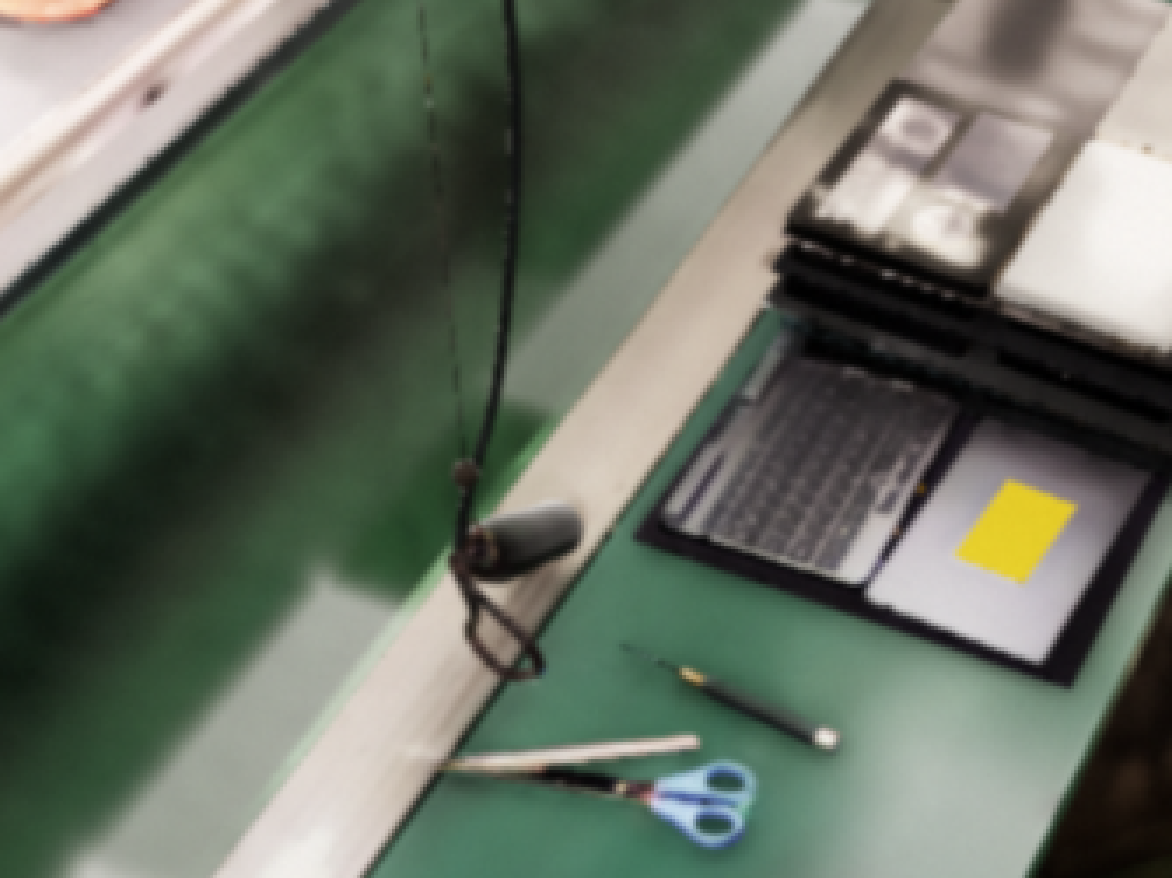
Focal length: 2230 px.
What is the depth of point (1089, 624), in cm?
137.2
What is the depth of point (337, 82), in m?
1.794
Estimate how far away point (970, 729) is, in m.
1.321
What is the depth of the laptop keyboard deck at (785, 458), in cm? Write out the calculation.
Real size ≈ 14.4 cm
Endpoints: (711, 435), (916, 499)
Apparent size = √((916 - 711)² + (499 - 435)²) = 215 px
Distance from the camera = focal length · real size / apparent size = 2230 · 14.4 / 215 = 149.4 cm
